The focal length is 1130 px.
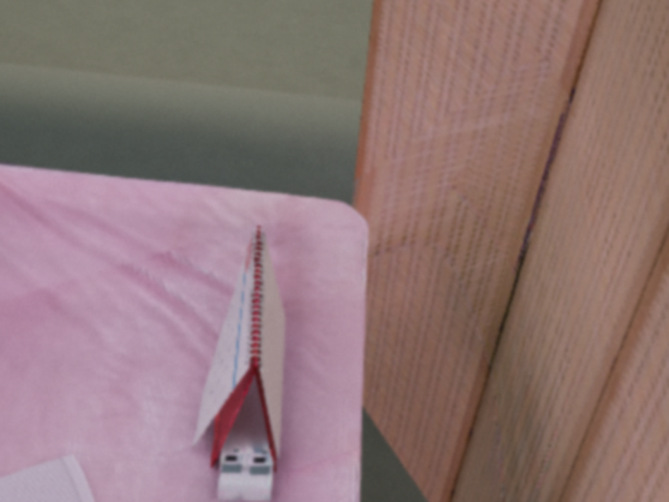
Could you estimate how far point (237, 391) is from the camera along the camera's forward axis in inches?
45.88

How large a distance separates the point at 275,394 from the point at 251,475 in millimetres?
89

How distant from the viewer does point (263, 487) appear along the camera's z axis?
3.858 ft

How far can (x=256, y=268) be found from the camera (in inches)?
47.09

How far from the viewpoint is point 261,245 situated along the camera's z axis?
1222 millimetres

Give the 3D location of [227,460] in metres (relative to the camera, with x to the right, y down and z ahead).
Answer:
(-0.114, 0.223, 1.196)

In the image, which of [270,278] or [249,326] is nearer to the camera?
[249,326]

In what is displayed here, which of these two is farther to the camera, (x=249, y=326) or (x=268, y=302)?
(x=268, y=302)

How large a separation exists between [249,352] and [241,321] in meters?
0.076

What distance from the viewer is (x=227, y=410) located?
47.12 inches

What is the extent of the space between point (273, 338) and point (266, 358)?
0.077 m

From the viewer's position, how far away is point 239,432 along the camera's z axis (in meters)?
1.225

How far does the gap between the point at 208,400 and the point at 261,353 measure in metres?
0.119

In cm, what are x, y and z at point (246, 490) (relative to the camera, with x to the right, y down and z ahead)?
(-9.3, 25.1, 117.5)

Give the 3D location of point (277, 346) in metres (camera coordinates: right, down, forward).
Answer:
(-0.064, 0.107, 1.255)

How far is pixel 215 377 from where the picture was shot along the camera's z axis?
1.214 metres

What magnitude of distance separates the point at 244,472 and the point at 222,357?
0.126 m

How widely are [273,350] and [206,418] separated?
10.7 cm

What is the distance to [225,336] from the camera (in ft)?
4.096

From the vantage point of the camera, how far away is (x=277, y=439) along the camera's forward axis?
3.896ft
